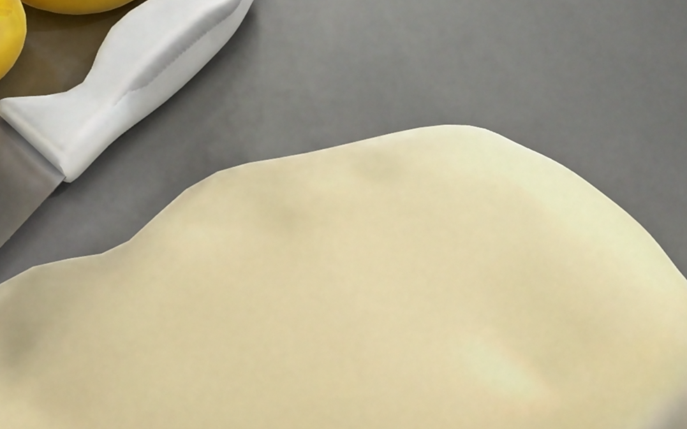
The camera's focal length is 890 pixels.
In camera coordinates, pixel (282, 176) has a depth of 22 cm.
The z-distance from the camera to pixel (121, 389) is 17 cm.
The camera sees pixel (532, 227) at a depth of 21 cm.
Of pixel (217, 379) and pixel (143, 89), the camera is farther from pixel (143, 89).
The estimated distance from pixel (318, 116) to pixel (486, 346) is 15 cm.
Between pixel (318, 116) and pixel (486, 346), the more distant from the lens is pixel (318, 116).
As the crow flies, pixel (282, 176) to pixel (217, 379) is 6 cm.
